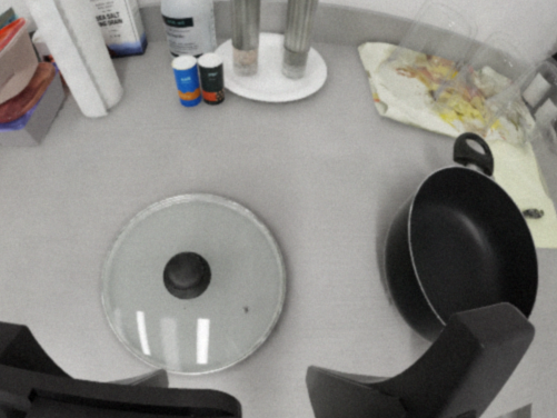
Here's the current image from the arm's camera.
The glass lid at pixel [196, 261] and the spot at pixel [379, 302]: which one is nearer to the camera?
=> the glass lid at pixel [196, 261]
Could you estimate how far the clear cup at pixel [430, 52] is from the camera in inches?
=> approx. 18.3 in
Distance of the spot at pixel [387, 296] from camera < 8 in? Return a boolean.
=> false
